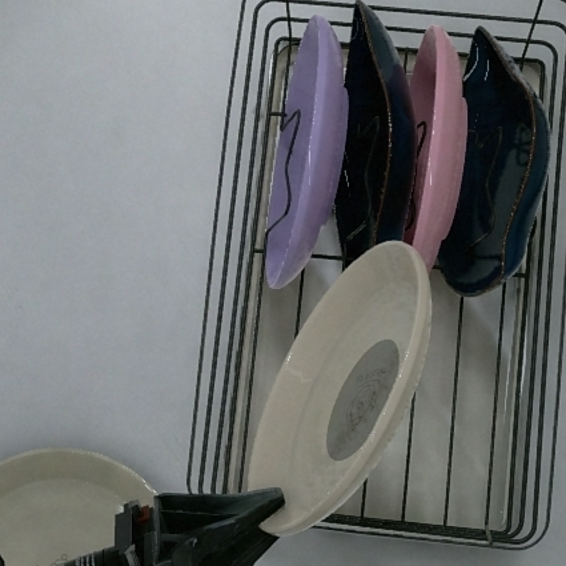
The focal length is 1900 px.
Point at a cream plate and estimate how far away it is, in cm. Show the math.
Location: (310, 422)
Edge pixels: (271, 534), (414, 249)
Span in the image = √((414 - 271)² + (534 - 249)²) = 319 px
Physical span ≈ 19.7 cm
Depth = focal length · physical span / span in the image = 1900 · 19.7 / 319 = 117.3 cm
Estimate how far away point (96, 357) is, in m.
1.48
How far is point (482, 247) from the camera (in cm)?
141.8
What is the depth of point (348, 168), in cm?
147.3
